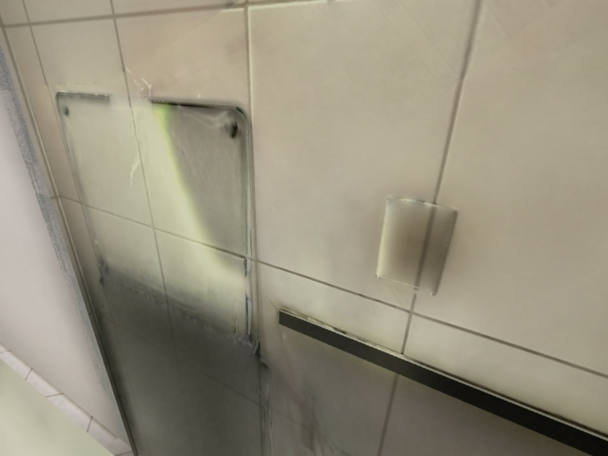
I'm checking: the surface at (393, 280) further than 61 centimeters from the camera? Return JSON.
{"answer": false}

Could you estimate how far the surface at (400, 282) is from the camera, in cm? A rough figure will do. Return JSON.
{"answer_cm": 42}

